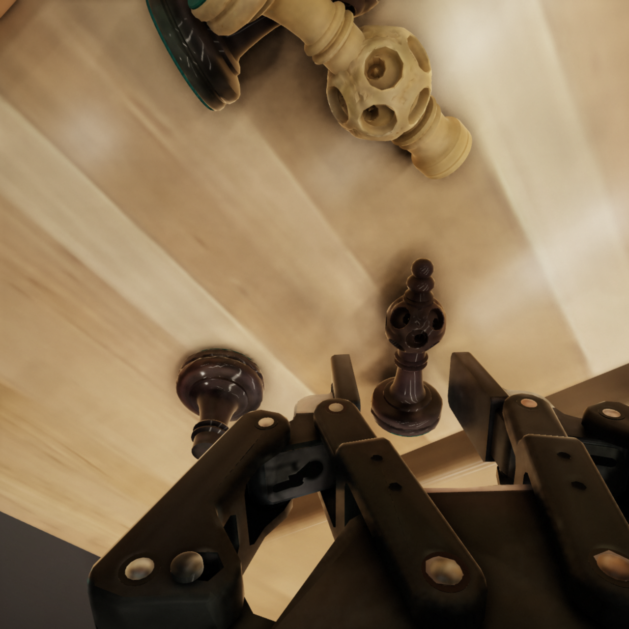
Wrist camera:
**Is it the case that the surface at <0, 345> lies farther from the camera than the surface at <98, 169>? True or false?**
true

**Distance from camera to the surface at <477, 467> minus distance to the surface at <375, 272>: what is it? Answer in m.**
0.074

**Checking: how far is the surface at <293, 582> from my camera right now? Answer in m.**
0.318

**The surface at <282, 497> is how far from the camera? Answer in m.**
0.116

